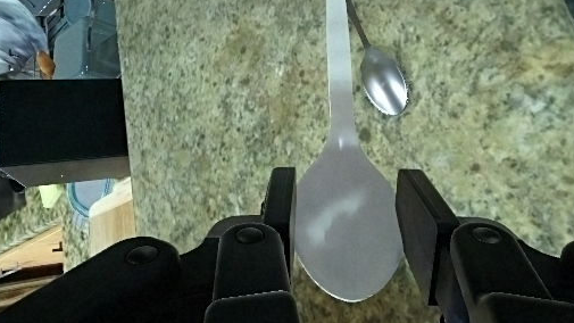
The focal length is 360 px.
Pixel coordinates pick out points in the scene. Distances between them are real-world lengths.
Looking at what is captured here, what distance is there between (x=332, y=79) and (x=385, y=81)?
14.4cm

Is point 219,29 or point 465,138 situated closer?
point 465,138

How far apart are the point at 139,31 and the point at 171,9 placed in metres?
0.07

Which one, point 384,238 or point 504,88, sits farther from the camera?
point 504,88

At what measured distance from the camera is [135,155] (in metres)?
0.49

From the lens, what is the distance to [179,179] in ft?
1.43

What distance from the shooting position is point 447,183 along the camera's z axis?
0.814 feet

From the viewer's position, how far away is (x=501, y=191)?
0.743 feet

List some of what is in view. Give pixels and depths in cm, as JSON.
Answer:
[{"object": "knife block", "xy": [32, 117], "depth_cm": 52.5}, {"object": "white plastic spoon", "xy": [347, 220], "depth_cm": 12.0}, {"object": "metal spoon", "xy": [377, 68], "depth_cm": 27.2}]

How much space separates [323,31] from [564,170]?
0.22 metres

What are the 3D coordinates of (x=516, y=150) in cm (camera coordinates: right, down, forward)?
(15.2, -0.7, 22.3)

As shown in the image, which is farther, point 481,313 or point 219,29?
point 219,29

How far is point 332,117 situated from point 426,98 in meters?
0.16

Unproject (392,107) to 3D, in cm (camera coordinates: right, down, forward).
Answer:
(8.4, -4.3, 27.3)

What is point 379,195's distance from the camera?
11.9cm

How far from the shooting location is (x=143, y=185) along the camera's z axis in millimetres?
477

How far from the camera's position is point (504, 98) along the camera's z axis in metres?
0.23

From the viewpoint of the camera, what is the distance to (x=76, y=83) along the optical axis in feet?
1.82
